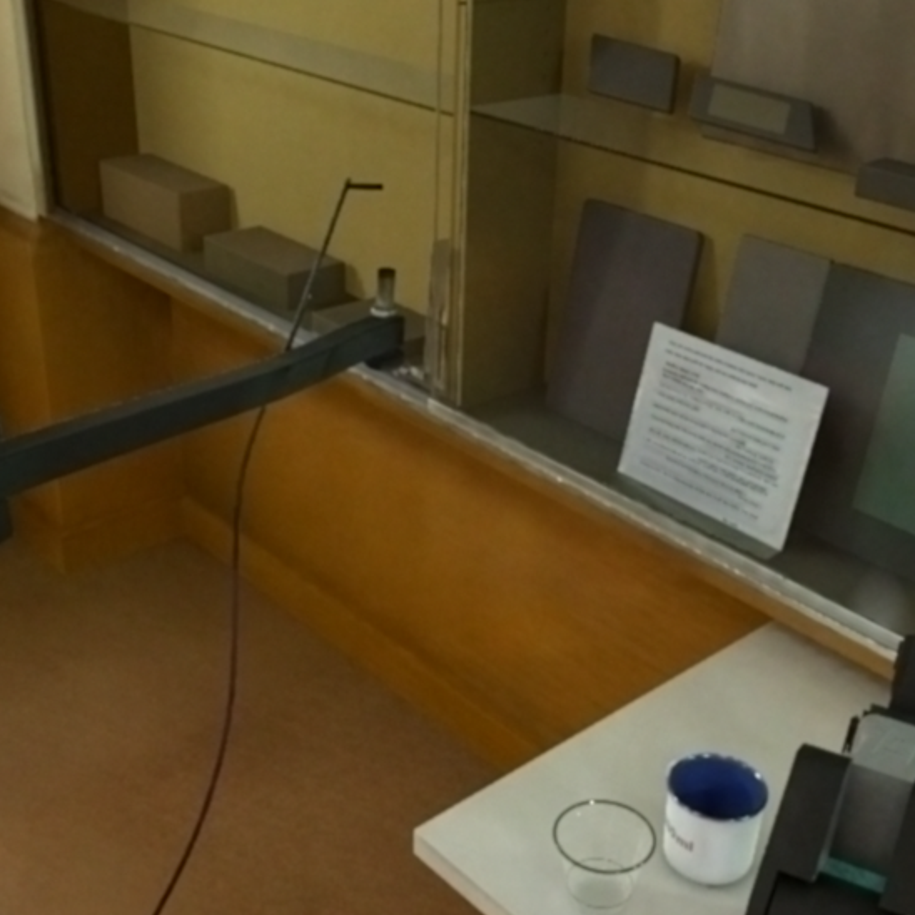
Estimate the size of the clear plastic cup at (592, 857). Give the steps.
True span ≈ 10.0 cm
Opposite edges: (571, 898), (622, 803)
Span in the image = √((622 − 571)² + (898 − 803)²) = 108 px
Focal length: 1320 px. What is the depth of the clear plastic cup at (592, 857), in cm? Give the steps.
Depth = focal length × true span ÷ span in the image = 1320 × 10.0 ÷ 108 = 122.2 cm
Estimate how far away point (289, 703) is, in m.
2.753
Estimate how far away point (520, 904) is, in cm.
124.9
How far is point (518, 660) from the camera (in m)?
2.473
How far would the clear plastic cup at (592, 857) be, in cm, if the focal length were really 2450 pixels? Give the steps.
Depth = focal length × true span ÷ span in the image = 2450 × 10.0 ÷ 108 = 226.9 cm
